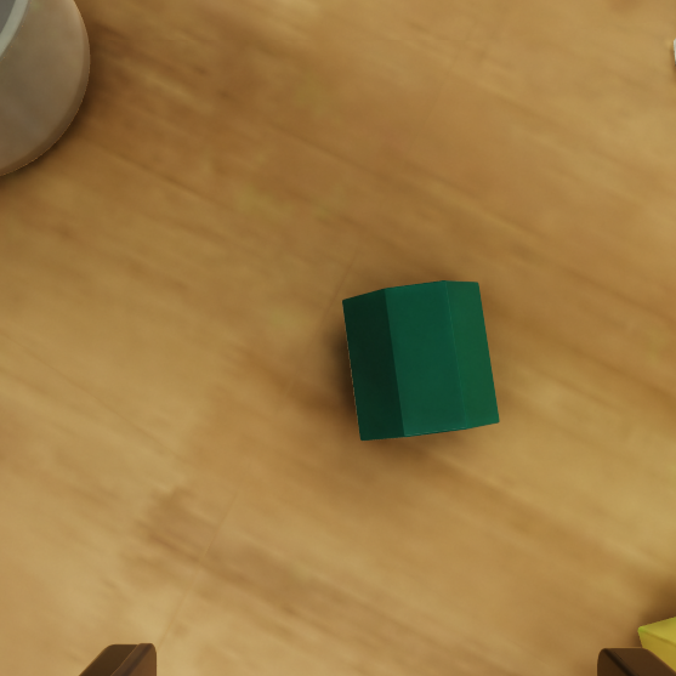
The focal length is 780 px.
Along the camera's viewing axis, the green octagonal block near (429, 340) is 7.7 inches out.
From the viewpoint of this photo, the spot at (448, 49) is 9.5 inches away.
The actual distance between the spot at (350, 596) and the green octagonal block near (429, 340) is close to 3.3 inches.
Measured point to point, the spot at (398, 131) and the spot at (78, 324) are 4.5 inches apart.
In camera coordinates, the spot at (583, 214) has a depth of 9.3 inches.
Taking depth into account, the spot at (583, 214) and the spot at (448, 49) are 2.6 inches apart.
